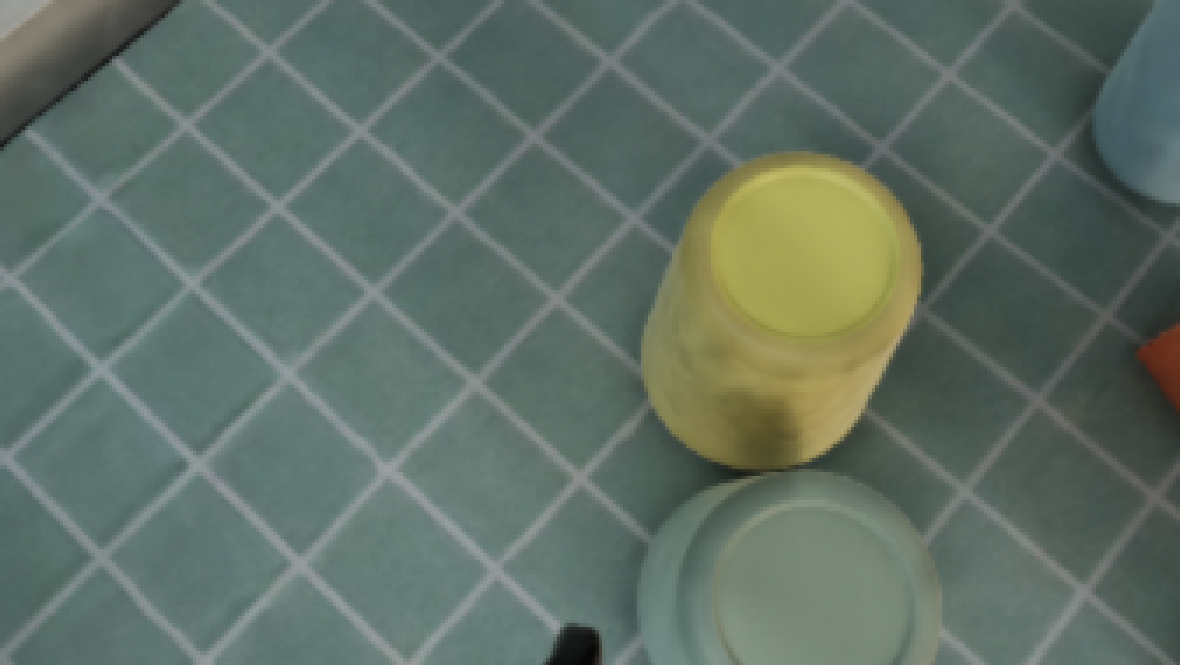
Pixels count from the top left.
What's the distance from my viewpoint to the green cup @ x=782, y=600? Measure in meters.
0.172 m
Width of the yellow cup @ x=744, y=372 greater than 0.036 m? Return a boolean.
True
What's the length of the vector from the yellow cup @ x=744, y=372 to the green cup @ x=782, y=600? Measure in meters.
0.053 m
